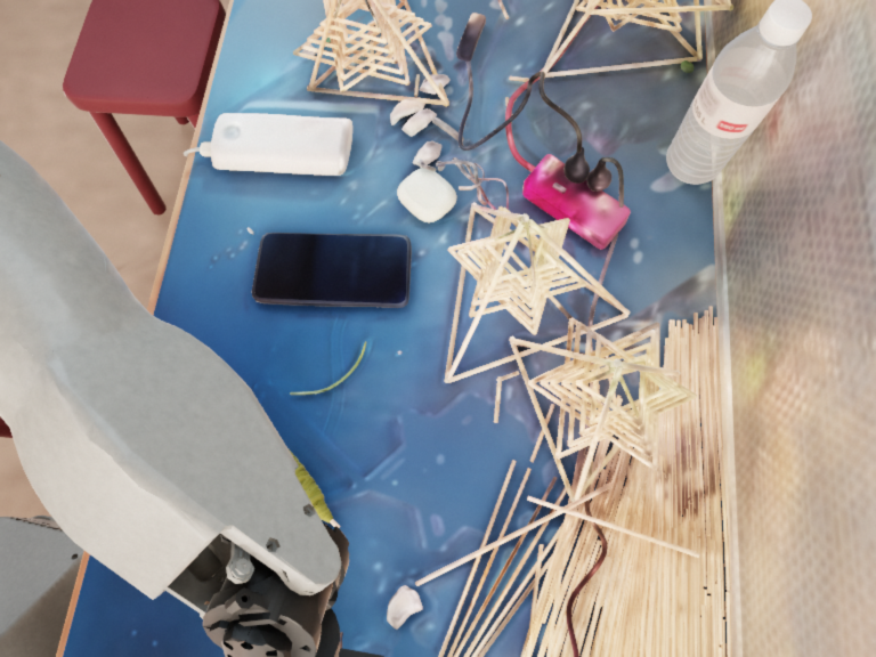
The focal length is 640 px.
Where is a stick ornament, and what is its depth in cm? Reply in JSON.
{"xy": [650, 412], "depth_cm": 56.1}
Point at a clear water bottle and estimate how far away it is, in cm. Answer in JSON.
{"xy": [746, 76], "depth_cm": 53.1}
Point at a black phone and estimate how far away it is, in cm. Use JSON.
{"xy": [282, 261], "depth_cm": 68.7}
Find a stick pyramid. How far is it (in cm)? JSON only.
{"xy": [392, 14], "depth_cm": 72.3}
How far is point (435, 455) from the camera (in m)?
0.623
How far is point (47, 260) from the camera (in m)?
0.334
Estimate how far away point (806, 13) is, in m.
0.490
